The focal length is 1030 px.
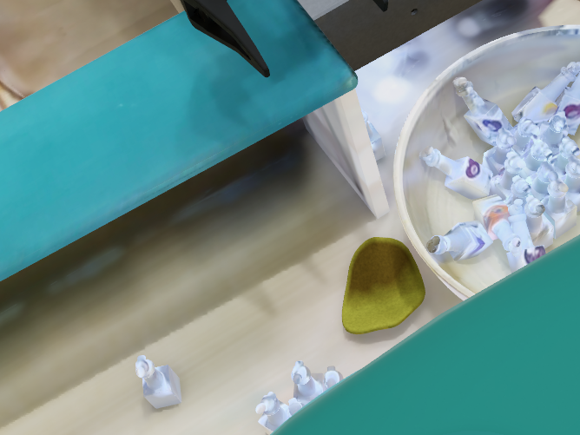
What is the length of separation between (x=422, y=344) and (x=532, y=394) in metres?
0.060

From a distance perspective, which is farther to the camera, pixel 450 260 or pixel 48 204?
pixel 450 260

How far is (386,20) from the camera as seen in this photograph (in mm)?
1146

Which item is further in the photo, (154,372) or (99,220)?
(154,372)

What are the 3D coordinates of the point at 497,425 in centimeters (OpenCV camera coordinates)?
(7.5, 7.5, 37.2)

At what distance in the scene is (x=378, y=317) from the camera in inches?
34.94

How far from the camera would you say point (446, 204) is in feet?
2.975

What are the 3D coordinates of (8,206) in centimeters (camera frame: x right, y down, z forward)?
(-21.2, -0.9, 77.9)

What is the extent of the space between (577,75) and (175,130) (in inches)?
14.41

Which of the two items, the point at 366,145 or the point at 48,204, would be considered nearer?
the point at 48,204

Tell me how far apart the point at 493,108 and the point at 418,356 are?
1.702 feet

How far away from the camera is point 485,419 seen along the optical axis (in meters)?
0.376

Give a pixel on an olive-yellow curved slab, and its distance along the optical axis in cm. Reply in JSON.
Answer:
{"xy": [390, 298], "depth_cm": 90.7}

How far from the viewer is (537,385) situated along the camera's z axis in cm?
37.7

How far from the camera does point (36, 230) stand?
2.501 feet

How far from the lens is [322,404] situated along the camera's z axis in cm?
43.0

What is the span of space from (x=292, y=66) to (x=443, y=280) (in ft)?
0.662

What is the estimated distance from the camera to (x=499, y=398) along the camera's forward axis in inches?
14.96
